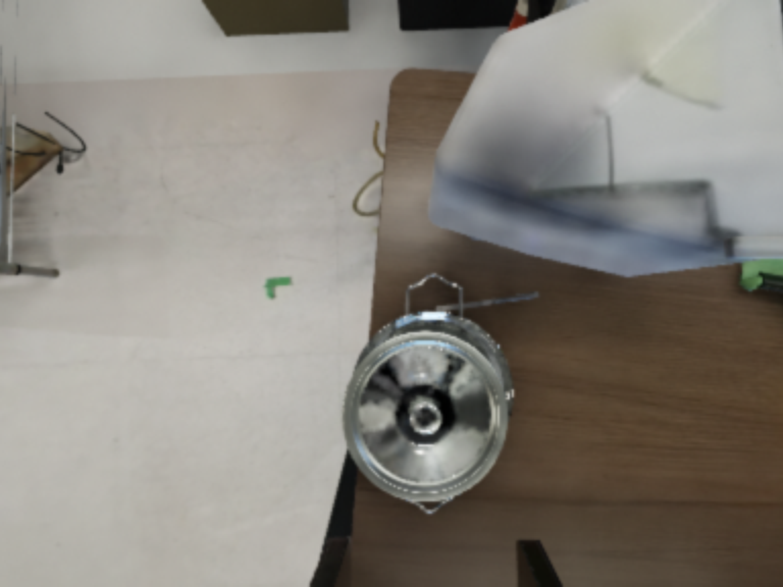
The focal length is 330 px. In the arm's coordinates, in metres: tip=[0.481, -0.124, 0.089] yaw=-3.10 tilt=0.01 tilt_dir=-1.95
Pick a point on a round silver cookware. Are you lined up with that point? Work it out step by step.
Round silver cookware: pixel (451, 431)
Going straight down, the gripper lands at: (427, 457)
Offset right in the picture ≈ 0.015 m
Offset up in the picture ≈ 0.016 m
Picture right, in the arm's axes = (cos(yaw), sin(yaw)) = (cos(-3.10), sin(-3.10)) = (-0.999, -0.042)
Picture up, in the arm's axes = (-sin(yaw), cos(yaw)) = (0.042, -0.999)
Move = offset right * picture right + offset up * picture up = 0.015 * (-0.999, -0.042) + 0.016 * (0.042, -0.999) = (-0.014, -0.017) m
Target = tip + move = (0.481, -0.124) + (-0.014, -0.017) = (0.467, -0.141) m
Distance to move = sqrt((-0.014)^2 + (-0.017)^2) = 0.022 m
Lined up (within 0.02 m)? 0.022 >= 0.02, so no
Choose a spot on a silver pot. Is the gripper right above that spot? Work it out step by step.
Silver pot: pixel (500, 361)
Going straight down, the gripper lands at: (427, 457)
Offset right in the picture ≈ 0.045 m
Offset up in the picture ≈ 0.055 m
Picture right, in the arm's axes = (cos(yaw), sin(yaw)) = (cos(-3.10), sin(-3.10)) = (-0.999, -0.042)
Picture up, in the arm's axes = (-sin(yaw), cos(yaw)) = (0.042, -0.999)
Move = offset right * picture right + offset up * picture up = 0.045 * (-0.999, -0.042) + 0.055 * (0.042, -0.999) = (-0.043, -0.057) m
Target = tip + move = (0.481, -0.124) + (-0.043, -0.057) = (0.438, -0.181) m
Distance to move = sqrt((-0.043)^2 + (-0.057)^2) = 0.071 m
Lined up (within 0.02 m)? 0.071 >= 0.02, so no
